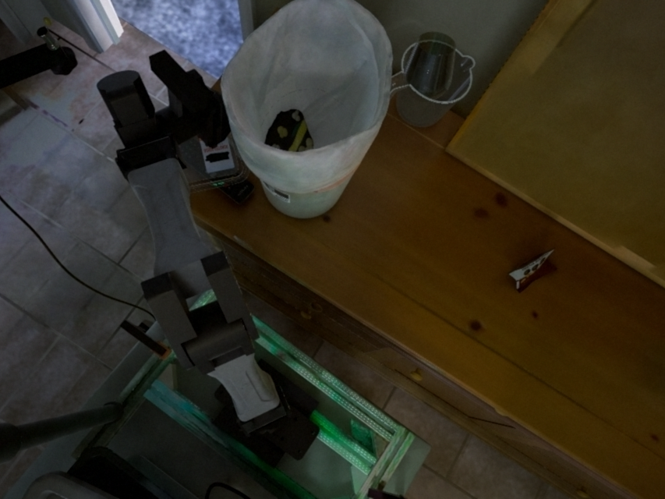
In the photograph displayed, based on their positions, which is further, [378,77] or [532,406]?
[532,406]

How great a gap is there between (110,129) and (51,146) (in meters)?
0.22

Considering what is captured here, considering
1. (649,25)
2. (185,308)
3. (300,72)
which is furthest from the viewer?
(300,72)

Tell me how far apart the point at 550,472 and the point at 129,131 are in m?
1.66

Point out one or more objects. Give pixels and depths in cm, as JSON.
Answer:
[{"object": "white plastic bin bag", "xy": [361, 76], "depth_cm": 66.4}]

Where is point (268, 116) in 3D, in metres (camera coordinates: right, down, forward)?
(-0.099, -0.208, 0.710)

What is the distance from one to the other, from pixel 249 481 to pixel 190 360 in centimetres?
46.7

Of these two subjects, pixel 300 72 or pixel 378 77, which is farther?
pixel 300 72

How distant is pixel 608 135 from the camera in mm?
691

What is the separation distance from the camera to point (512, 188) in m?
0.91

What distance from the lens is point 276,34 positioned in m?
0.62

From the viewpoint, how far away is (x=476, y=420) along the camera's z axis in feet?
4.88

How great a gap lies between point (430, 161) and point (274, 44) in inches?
16.53

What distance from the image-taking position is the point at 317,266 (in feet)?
2.76

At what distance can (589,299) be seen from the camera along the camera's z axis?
0.88m

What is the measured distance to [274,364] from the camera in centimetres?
91.4

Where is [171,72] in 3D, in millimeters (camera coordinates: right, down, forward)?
(-216, -239, 616)

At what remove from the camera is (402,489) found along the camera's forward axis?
2.887ft
